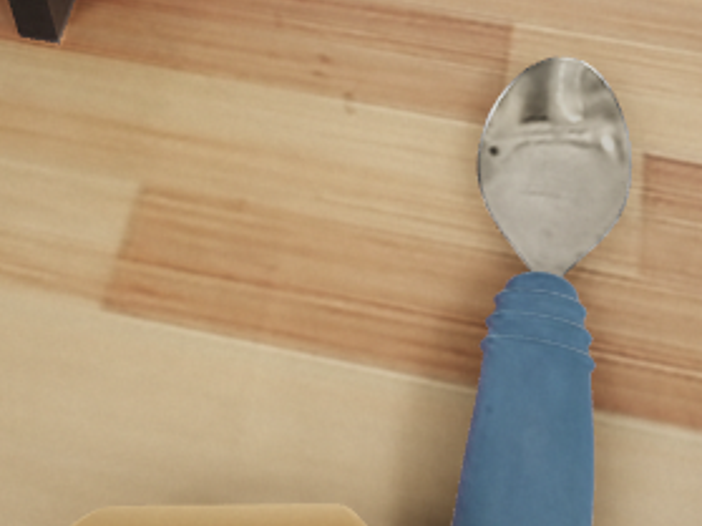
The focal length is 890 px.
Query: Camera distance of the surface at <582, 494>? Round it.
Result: 15cm
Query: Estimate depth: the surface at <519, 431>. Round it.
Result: 15cm
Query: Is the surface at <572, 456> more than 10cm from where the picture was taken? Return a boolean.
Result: true
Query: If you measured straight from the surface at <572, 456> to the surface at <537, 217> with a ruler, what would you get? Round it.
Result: 5cm
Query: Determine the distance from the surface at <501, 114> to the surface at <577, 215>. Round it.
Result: 3cm
